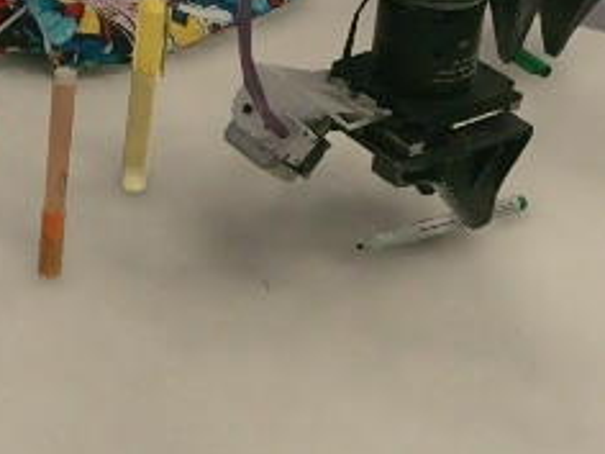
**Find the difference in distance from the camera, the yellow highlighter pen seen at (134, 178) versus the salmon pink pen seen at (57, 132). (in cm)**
12.8 centimetres

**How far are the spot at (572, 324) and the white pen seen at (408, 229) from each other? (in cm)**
11.0 centimetres

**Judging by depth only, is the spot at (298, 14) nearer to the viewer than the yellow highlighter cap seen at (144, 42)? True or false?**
false

